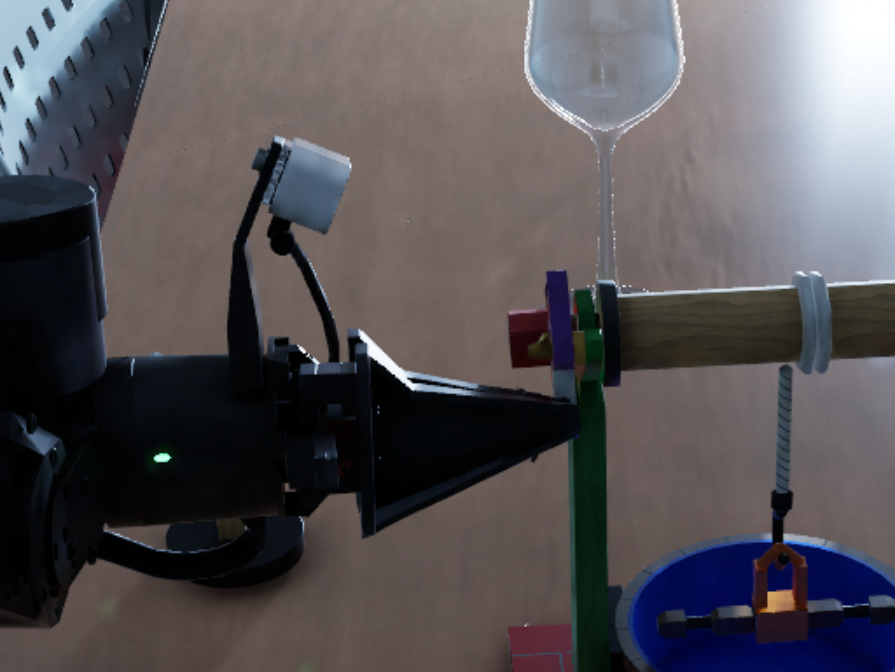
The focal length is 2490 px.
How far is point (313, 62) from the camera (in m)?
1.573
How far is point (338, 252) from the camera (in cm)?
134.2
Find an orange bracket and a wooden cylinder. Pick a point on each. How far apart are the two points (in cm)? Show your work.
Orange bracket: pixel (783, 618), depth ≈ 93.1 cm
Wooden cylinder: pixel (829, 324), depth ≈ 87.4 cm
Gap in the image plane ≈ 11.0 cm
Depth gap = 93.1 - 87.4 = 5.7 cm
Total distance = √(gap in the image plane² + depth gap²) = √(11.0² + 5.7²) = 12.4 cm
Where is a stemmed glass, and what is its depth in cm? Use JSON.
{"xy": [577, 62], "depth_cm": 115.8}
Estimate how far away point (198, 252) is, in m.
1.344
